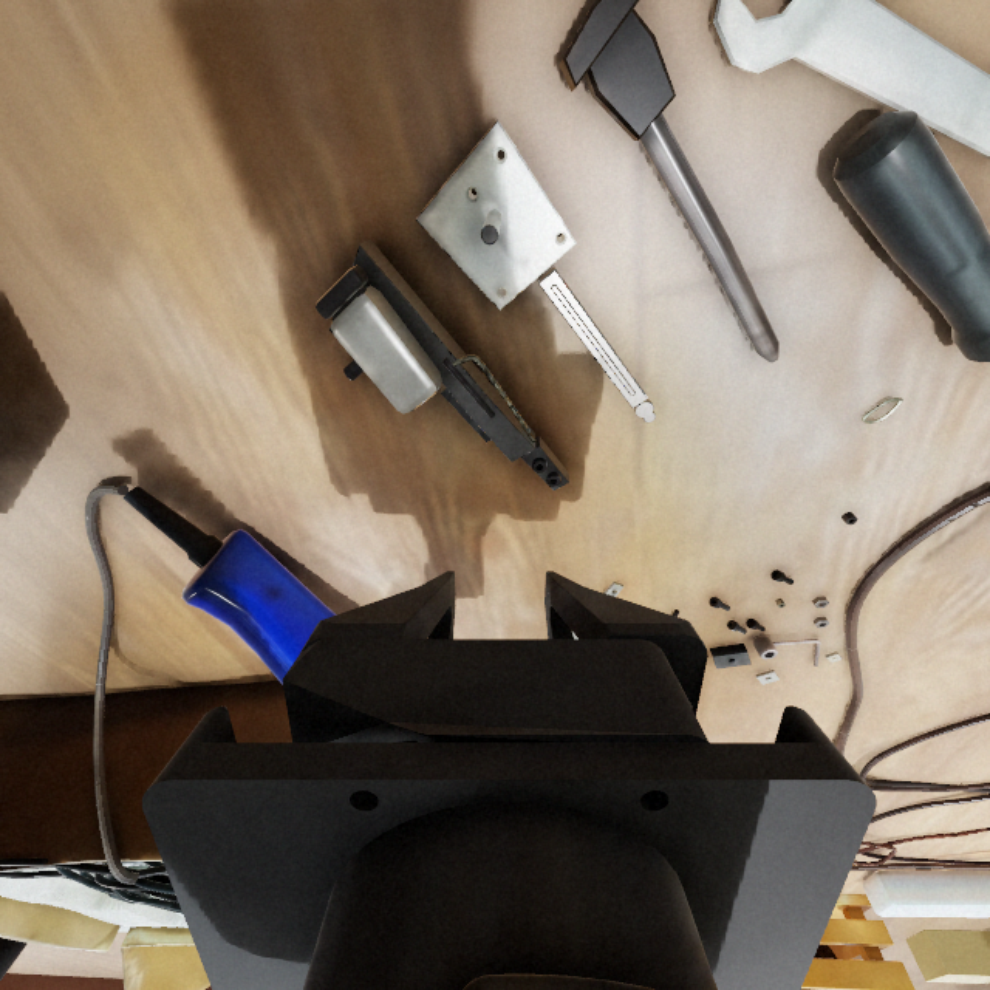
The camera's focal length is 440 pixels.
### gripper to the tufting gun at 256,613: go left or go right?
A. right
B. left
B

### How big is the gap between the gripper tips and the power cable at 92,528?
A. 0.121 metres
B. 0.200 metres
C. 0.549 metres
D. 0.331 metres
B

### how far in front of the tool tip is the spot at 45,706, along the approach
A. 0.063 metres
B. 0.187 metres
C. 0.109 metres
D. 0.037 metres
C

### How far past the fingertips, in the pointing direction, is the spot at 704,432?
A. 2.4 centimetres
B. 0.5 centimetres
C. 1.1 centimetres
A

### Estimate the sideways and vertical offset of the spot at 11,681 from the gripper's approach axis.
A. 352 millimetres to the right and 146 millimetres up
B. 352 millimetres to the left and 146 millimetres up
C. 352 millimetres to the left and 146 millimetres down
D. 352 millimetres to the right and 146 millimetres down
C

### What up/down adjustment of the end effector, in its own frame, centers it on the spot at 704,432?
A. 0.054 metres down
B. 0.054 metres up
B

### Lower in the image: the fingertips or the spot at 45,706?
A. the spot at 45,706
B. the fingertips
A

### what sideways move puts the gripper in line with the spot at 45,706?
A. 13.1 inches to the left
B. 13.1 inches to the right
A

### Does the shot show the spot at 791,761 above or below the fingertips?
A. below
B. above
A

